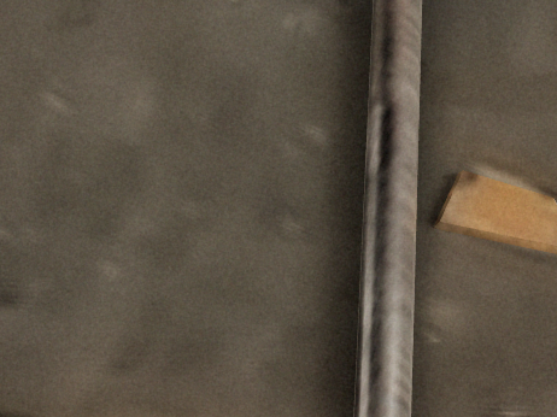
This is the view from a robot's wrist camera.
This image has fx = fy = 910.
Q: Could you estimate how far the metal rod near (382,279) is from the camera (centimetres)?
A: Approximately 10.8 centimetres.
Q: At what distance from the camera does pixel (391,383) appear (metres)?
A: Maybe 0.103 metres.
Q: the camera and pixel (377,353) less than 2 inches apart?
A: no
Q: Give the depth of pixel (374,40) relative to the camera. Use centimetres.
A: Depth: 12.4 centimetres.
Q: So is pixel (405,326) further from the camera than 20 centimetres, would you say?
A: no
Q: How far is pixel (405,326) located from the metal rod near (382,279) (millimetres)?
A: About 6 millimetres, straight-line.
